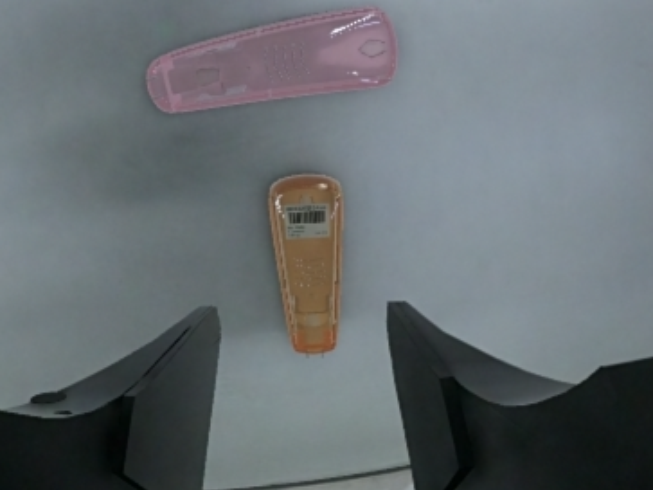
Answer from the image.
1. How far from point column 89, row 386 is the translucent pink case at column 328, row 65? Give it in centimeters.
12.2 centimeters
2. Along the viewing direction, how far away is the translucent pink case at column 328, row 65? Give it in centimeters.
I'd say 15.6 centimeters.
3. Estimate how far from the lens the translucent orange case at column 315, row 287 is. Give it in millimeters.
I'd estimate 202 millimeters.
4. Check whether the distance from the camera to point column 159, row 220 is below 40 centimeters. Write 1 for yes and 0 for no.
1
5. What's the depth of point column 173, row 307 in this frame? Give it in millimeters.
About 220 millimeters.
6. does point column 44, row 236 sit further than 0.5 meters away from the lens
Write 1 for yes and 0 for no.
0
